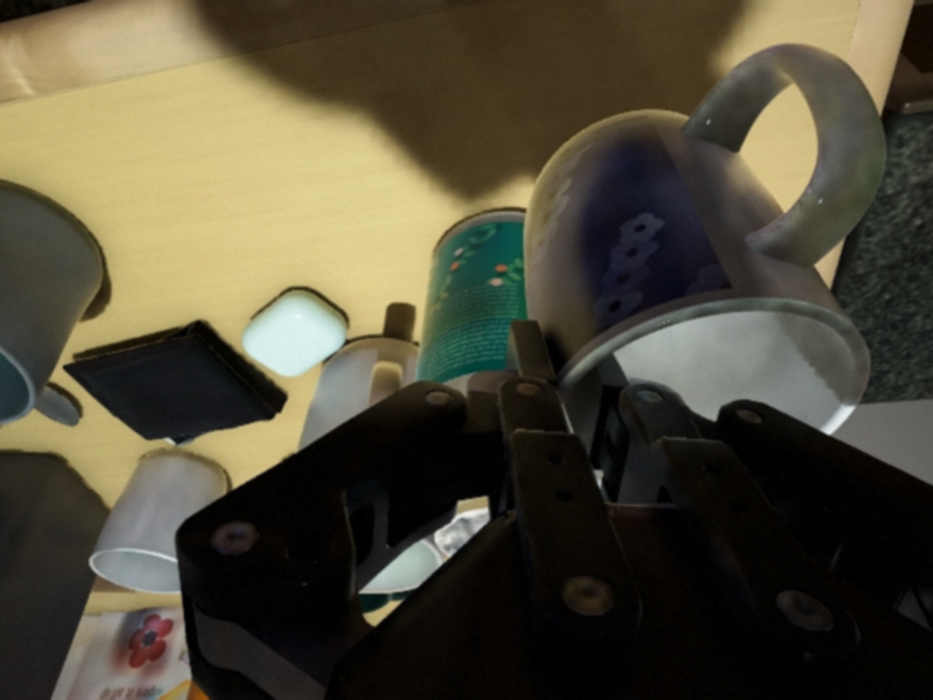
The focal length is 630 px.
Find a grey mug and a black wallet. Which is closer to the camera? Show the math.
Grey mug: pixel (6, 301), depth ≈ 27.2 cm
Black wallet: pixel (166, 387), depth ≈ 39.4 cm
Depths: 27.2 < 39.4
Answer: grey mug
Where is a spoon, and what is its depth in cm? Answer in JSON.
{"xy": [47, 403], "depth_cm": 43.8}
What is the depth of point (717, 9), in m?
0.236
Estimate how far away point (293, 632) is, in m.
0.079
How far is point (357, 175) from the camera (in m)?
0.296
